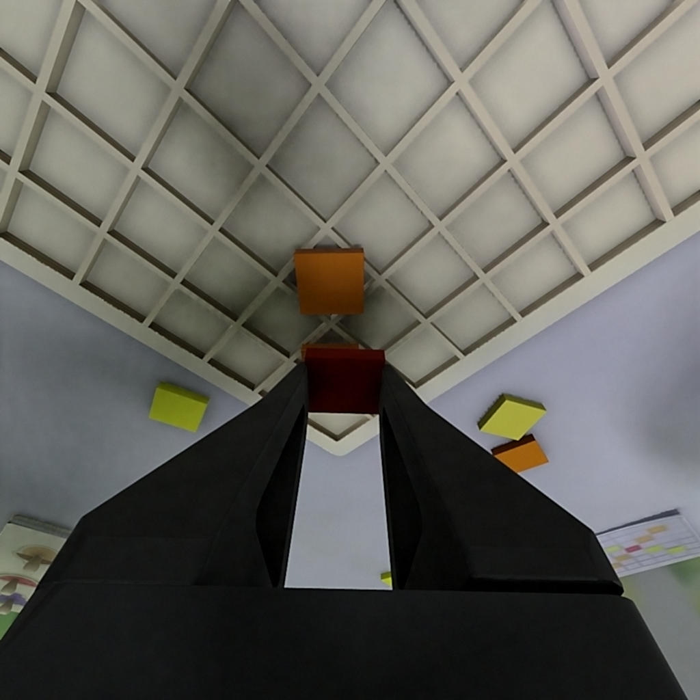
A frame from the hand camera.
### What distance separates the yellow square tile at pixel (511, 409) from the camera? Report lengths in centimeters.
17.8 cm

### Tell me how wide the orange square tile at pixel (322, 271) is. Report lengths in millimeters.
26 mm

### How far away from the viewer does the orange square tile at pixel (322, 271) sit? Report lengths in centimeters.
12.6 cm

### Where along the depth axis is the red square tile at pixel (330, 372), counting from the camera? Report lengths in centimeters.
11.0 cm

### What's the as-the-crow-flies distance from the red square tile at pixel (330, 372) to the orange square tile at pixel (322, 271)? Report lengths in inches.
1.6 in

